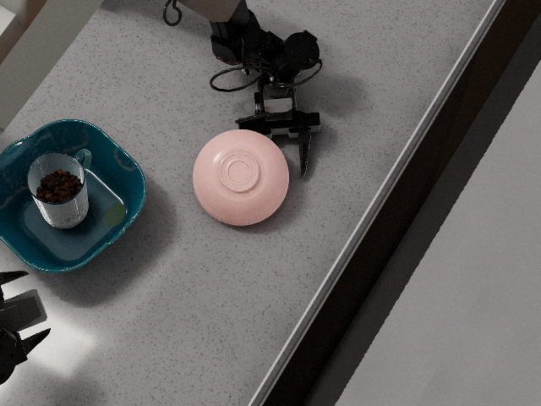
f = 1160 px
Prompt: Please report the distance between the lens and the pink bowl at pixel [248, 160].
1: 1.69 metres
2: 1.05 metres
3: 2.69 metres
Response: 1

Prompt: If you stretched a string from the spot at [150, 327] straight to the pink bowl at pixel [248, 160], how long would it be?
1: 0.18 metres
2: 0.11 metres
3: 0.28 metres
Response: 3

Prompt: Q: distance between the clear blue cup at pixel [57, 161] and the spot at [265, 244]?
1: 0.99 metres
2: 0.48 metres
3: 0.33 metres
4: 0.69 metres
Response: 3

